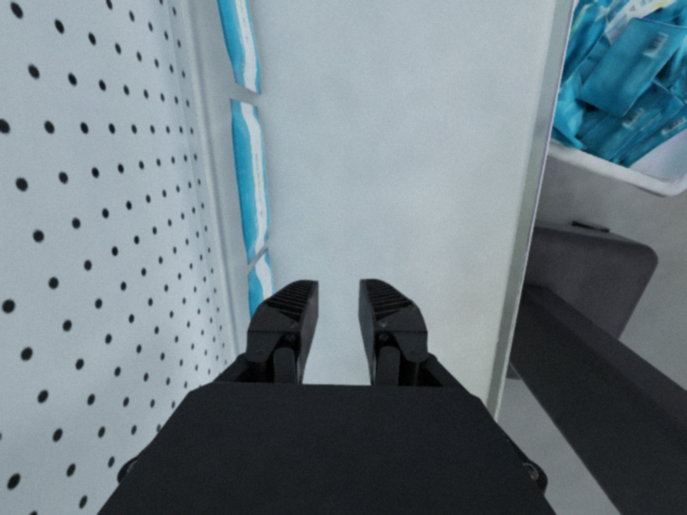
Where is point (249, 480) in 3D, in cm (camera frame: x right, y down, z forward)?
(-1.8, 4.2, 6.5)

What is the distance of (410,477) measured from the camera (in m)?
0.066

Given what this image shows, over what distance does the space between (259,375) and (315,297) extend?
0.068 metres

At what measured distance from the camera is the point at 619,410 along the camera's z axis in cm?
52.7

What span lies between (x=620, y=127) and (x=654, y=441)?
456 millimetres

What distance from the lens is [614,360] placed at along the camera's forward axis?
0.595 meters

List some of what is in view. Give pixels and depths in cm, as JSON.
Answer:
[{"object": "wipe packet", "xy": [614, 87], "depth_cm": 50.2}]

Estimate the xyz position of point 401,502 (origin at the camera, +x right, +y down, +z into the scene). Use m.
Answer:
(0.010, 0.044, 0.061)

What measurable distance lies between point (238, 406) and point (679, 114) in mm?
721

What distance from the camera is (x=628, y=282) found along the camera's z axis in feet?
2.982

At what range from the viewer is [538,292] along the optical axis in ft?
2.818

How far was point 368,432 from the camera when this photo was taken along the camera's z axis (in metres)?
0.076

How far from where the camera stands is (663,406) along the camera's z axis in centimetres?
49.2

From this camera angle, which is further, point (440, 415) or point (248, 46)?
point (248, 46)

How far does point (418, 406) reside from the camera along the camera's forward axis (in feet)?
0.274

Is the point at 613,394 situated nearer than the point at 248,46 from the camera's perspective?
No

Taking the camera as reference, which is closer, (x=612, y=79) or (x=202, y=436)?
(x=202, y=436)
